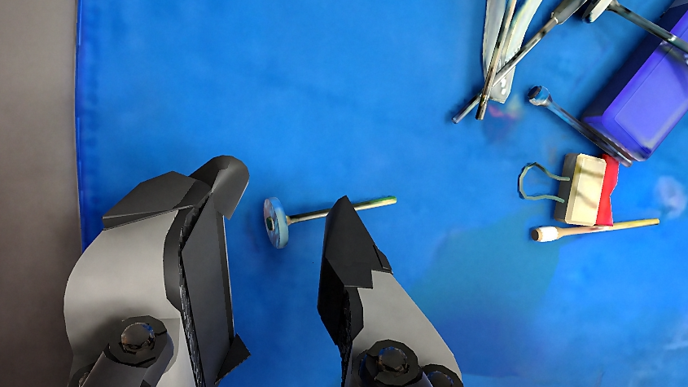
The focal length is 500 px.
<question>distance camera the white wheel bur at (594,10)
I need it in cm.</question>
<answer>Around 15.6 cm.</answer>
<question>What's the range from the camera to the point at (212,230)? I need it in cm.</question>
<answer>Maybe 9.8 cm.</answer>
<question>Compute the norm of the vector from the light blue bur at (275,218) to the point at (43,105). I need it in cm.</question>
<answer>I'd say 7.0 cm.</answer>
<question>Is the separation between the cream binder clip at (575,190) and the camera under 40 cm?</question>
<answer>Yes</answer>
<question>Now find how far the cream binder clip at (575,190) is from the white wheel bur at (594,10). I need it in cm.</question>
<answer>My estimate is 5.2 cm.</answer>
<question>depth of the point at (35,362)
I need it in cm.</question>
<answer>13.7 cm.</answer>
<question>What's the camera-distance offset of the point at (595,267) beyond the light blue bur at (275,218)? I need it in cm.</question>
<answer>Roughly 4.5 cm farther from the camera.</answer>
